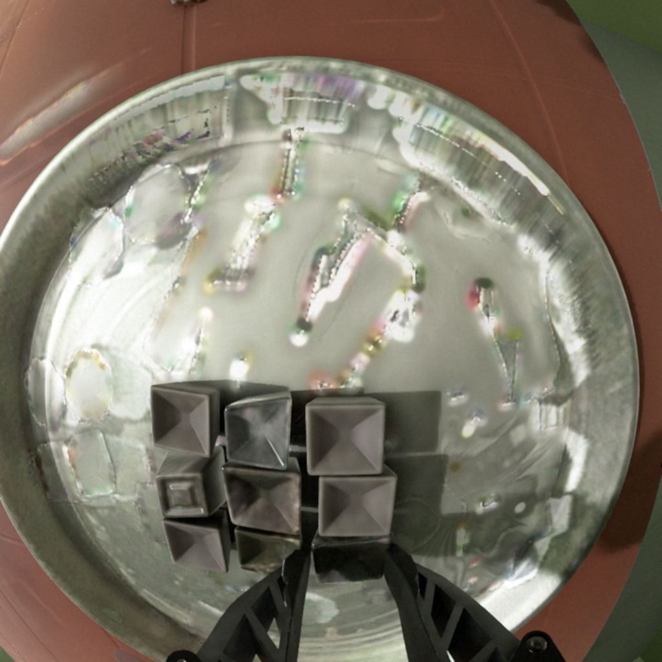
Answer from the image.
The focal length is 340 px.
Q: how far is the point at (168, 461) off the gripper centerline, left or right, in inches?
A: left 2.5 inches
Q: What left-right shift would put the TCP in line with the point at (126, 437), in inches?
A: left 3.5 inches
Q: Left or right: where is the point at (634, 455) relative to the jaws?
A: right
Q: Give the along-axis distance from the fingertip plane to the point at (126, 437). Give it in inches.
A: 0.6 inches
Q: How far does the arm still need to advance before the fingertips are even with the point at (634, 455), in inches?
A: 0.7 inches
